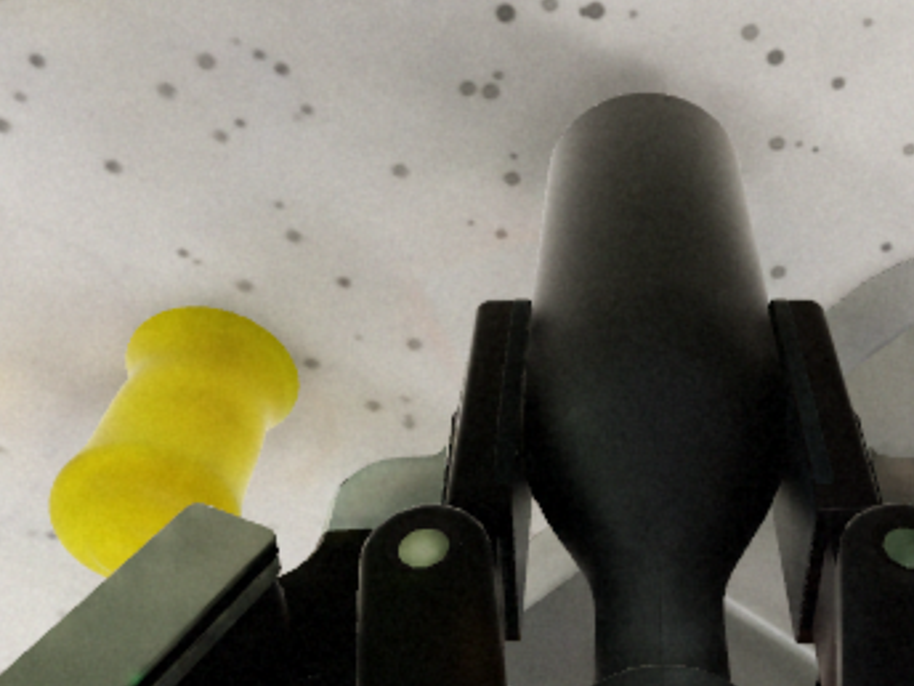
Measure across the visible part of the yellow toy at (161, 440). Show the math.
Actual size: about 2.9 cm
Opposite edges: (106, 410), (246, 486)
Size in the image = sqrt((246 - 106)^2 + (486 - 410)^2) = 159 px
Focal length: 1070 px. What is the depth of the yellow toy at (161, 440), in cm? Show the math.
Depth = focal length * actual size / size in the image = 1070 * 2.9 / 159 = 19.5 cm
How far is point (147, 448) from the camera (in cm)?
18.1
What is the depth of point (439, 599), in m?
0.092
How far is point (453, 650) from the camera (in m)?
0.088
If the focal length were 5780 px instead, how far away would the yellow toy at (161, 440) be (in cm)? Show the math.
Depth = focal length * actual size / size in the image = 5780 * 2.9 / 159 = 105.4 cm
